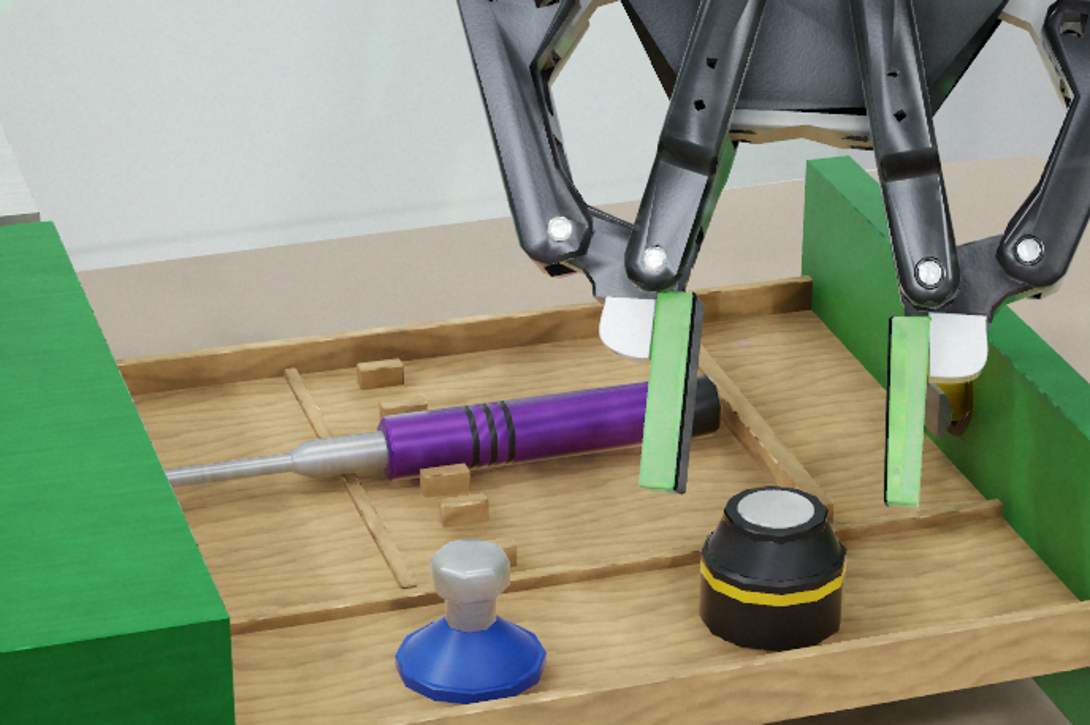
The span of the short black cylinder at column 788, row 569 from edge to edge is one inch.
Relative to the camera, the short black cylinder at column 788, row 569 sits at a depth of twenty-three inches.
